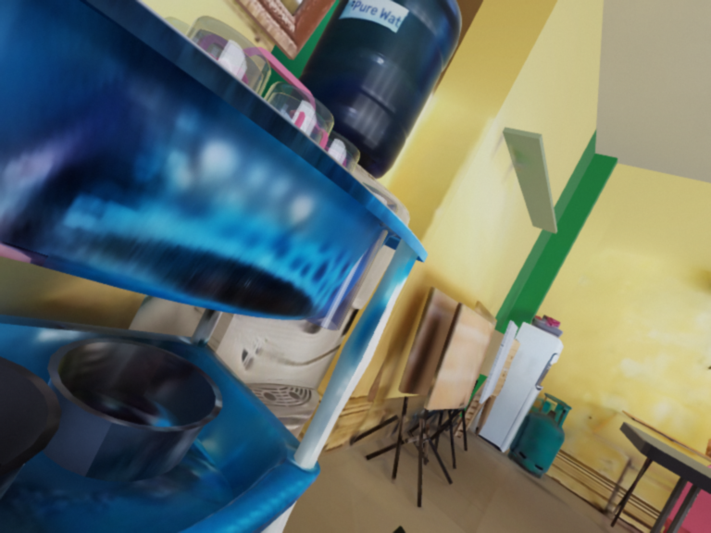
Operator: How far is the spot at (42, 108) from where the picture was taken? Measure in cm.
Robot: 14.3 centimetres
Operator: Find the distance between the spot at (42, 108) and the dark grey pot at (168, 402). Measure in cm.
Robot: 41.5 centimetres
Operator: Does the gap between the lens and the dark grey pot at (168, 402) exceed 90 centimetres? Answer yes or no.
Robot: no
